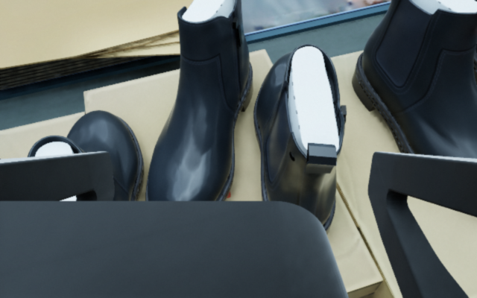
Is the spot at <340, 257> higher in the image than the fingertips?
no
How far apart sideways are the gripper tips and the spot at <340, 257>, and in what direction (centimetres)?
right: 9.9
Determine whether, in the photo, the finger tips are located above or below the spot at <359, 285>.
above
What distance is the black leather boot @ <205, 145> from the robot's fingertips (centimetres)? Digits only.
27.6
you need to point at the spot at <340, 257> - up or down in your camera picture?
down
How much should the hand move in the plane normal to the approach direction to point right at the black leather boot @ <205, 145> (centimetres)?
left: 3.4, down: 9.9
